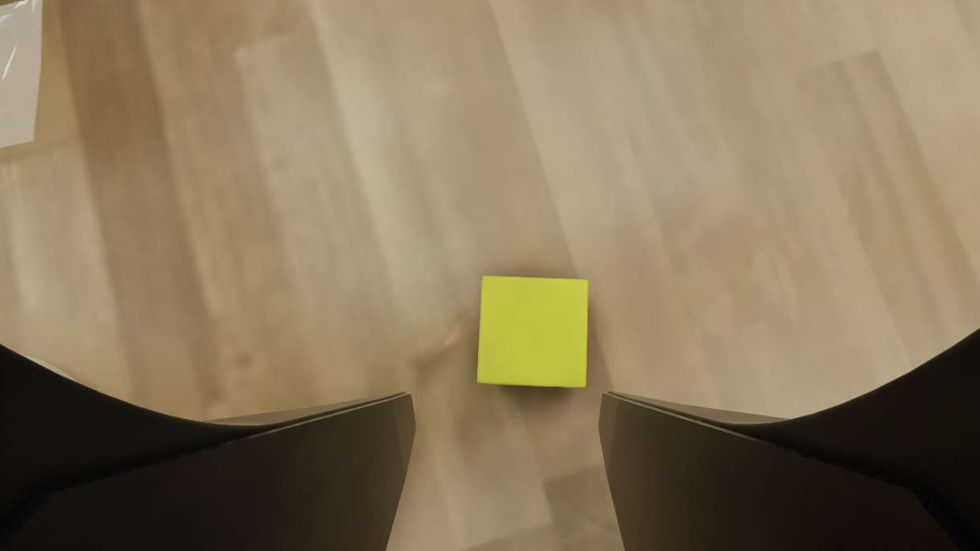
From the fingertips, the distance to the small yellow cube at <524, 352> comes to 1.4 centimetres.
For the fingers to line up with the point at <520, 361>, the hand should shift 0.3 centimetres right.
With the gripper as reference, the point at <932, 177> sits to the right.
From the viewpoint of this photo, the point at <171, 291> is 15.1 centimetres away.
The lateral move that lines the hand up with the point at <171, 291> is 10.0 centimetres left.
